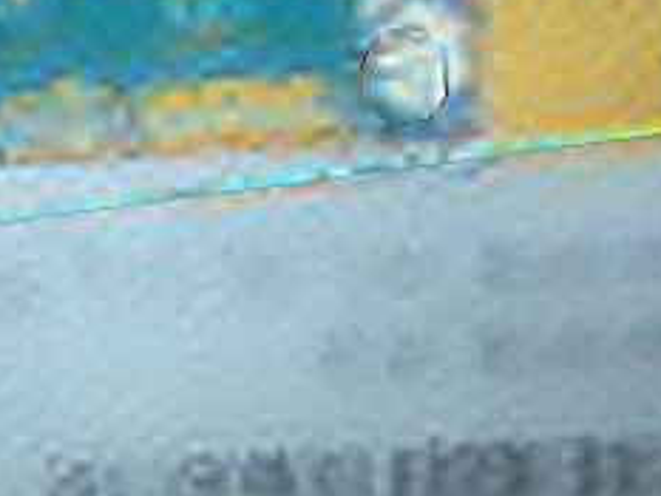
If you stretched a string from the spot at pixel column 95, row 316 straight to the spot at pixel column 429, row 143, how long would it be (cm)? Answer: Somewhere around 1.8 centimeters.
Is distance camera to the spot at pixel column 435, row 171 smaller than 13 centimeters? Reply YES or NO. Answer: YES
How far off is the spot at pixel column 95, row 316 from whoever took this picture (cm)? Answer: About 9.7 centimeters from the camera.
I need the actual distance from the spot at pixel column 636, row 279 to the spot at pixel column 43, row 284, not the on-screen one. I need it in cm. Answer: approx 2.9 centimeters
